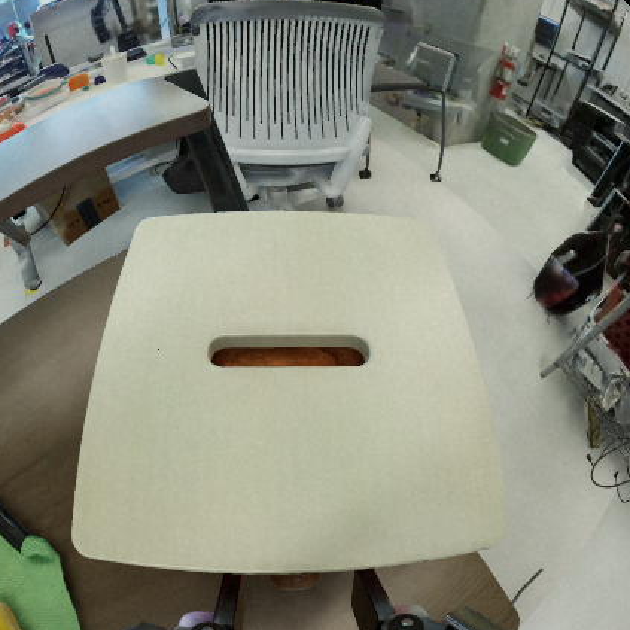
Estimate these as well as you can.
- further back: the surface at <109, 492> or the surface at <73, 146>: The surface at <73, 146>.
- closer one (the surface at <155, 608>, the surface at <291, 405>): The surface at <291, 405>.
- the surface at <417, 611> distance from lens: 87 millimetres.
- lens-to-surface at <578, 319> distance: 1328 millimetres.
- the surface at <154, 332> distance to camera: 120 millimetres.
- measured distance the surface at <578, 319> to the surface at <291, 405>: 1734 millimetres.
